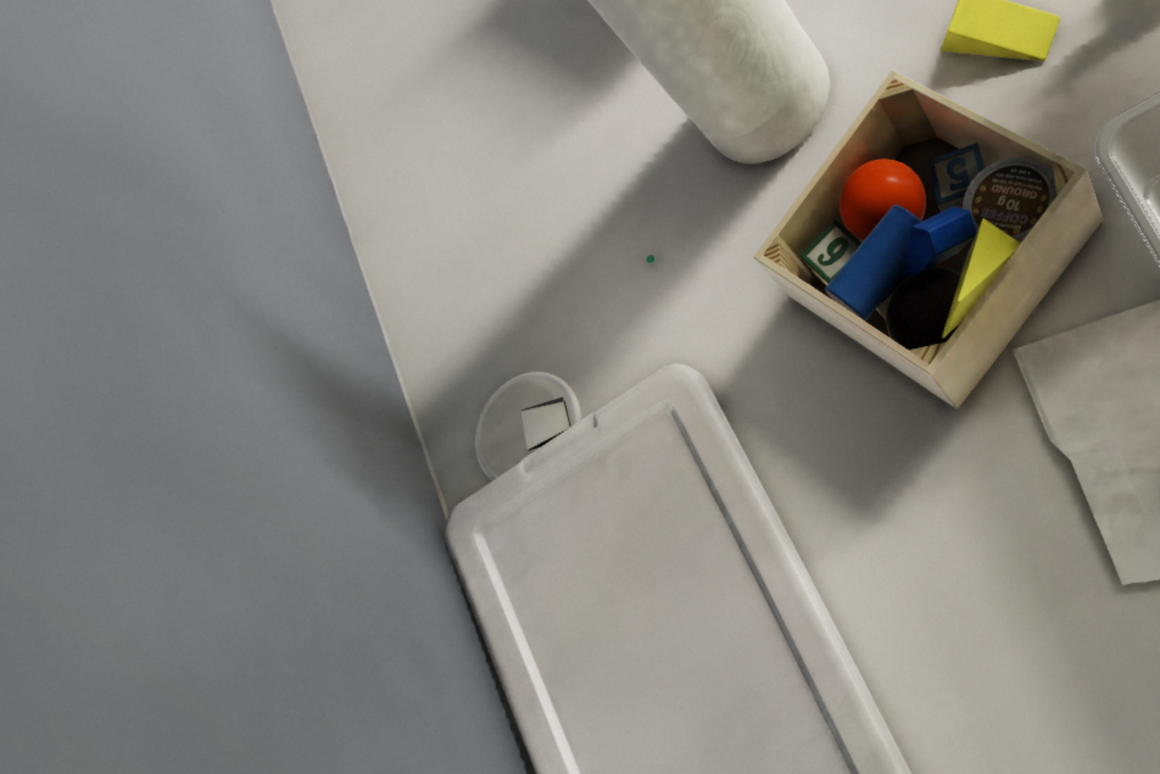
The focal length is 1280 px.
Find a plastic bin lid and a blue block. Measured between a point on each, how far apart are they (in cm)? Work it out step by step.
Plastic bin lid: at (721, 631), depth ≈ 73.9 cm
Blue block: at (953, 229), depth ≈ 67.9 cm
Gap across the image ≈ 25.2 cm
Depth gap = 73.9 − 67.9 = 6.0 cm
Distance = √(gap across the image² + depth gap²) = √(25.2² + 6.0²) = 25.9 cm
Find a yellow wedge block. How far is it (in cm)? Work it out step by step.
Pixel: (977, 12)
Opposite edges: (951, 19), (1050, 47)
Size in pixels = √((1050 − 951)² + (47 − 19)²) = 103 px
Actual size ≈ 6.0 cm
Distance from the camera = focal length × actual size / size in pixels = 1280 × 6.0 / 103 = 74.6 cm
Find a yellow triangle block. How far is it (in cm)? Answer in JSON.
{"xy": [983, 256], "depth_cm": 66.1}
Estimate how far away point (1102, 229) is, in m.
0.710
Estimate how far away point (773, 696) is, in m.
0.715
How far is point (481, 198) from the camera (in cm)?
92.1
